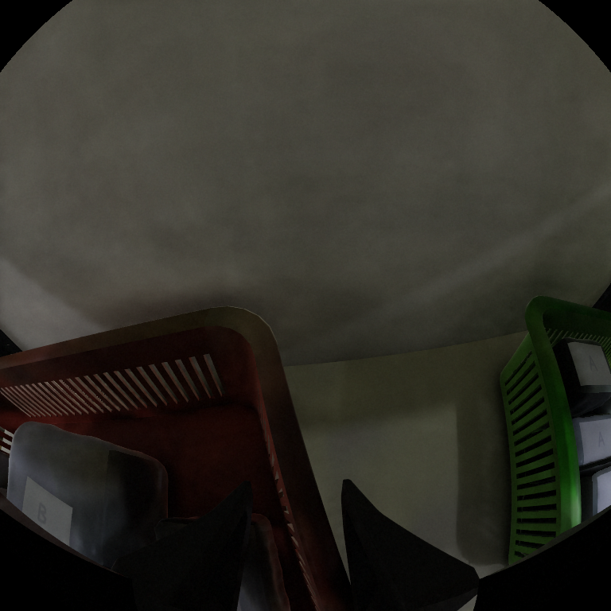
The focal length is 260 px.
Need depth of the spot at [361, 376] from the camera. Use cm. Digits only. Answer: 22.5
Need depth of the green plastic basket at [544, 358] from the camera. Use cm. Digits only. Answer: 13.0
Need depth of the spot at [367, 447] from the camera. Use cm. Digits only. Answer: 18.3
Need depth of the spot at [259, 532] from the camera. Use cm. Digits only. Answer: 10.3
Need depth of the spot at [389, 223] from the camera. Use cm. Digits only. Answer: 13.6
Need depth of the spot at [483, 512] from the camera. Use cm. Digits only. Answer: 13.4
